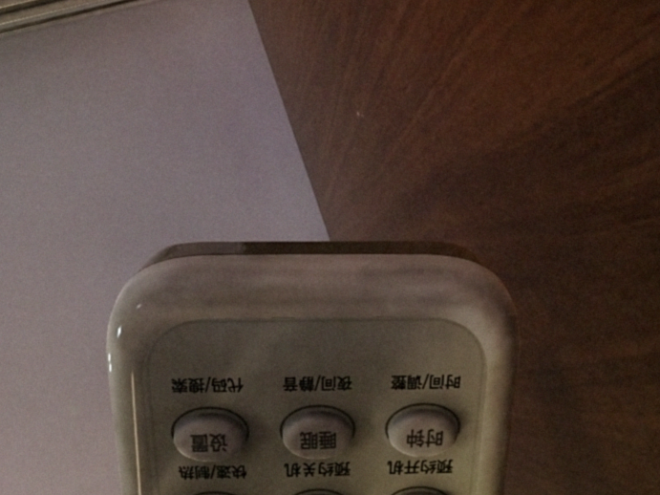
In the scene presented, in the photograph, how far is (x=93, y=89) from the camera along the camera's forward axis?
764mm

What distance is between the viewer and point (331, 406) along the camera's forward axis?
0.246ft

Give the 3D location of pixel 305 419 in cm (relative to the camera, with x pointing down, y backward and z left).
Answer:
(2.0, -7.4, 0.3)

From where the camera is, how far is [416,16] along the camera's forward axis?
0.282 m

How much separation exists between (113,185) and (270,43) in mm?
250

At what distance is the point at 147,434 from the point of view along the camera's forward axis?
0.075 meters

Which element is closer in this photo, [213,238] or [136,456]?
[136,456]

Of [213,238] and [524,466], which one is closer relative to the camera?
[524,466]

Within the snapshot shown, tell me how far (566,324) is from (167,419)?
194 mm

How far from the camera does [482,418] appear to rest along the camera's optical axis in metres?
0.076

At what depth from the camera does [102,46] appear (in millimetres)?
772

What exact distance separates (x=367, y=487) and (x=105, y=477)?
708 millimetres

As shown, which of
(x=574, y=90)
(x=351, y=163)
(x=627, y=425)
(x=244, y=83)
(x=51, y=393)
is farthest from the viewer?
(x=244, y=83)

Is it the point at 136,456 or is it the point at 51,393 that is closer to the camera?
the point at 136,456

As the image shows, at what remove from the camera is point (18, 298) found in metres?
0.720

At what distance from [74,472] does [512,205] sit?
62.6cm

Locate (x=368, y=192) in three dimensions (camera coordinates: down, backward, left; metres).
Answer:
(-0.040, -0.464, -0.028)

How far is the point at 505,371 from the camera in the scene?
7.5 cm

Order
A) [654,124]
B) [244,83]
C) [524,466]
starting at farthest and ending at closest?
[244,83] → [524,466] → [654,124]

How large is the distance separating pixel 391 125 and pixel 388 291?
0.998 feet

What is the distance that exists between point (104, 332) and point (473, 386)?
70.9 centimetres

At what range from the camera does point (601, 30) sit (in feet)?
0.553

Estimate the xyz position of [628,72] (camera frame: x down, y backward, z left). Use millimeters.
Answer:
(-45, -163, -76)
